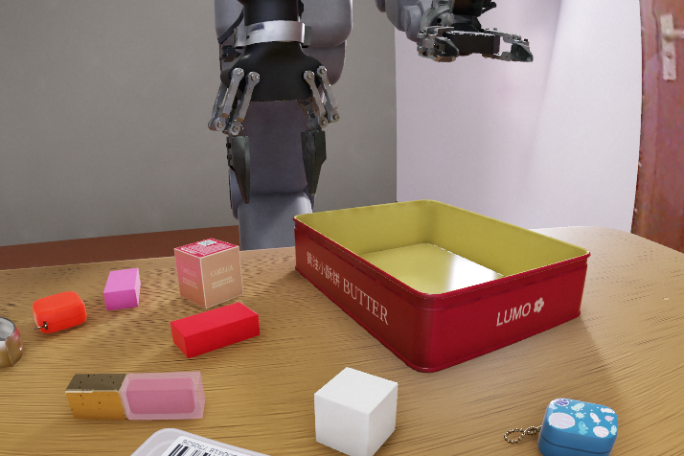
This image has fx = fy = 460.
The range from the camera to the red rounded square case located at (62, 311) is 34 centimetres.
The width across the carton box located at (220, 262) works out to 6 centimetres.
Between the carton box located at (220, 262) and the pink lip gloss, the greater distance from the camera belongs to the carton box.
